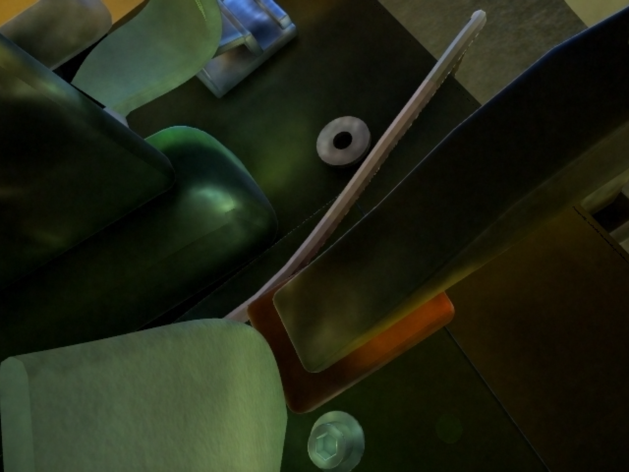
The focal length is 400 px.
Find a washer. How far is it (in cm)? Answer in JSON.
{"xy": [338, 129], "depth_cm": 13.6}
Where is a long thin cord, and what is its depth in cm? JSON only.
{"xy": [429, 87], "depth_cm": 10.7}
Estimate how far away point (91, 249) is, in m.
0.109
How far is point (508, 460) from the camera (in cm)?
8.3
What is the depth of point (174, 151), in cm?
11.6
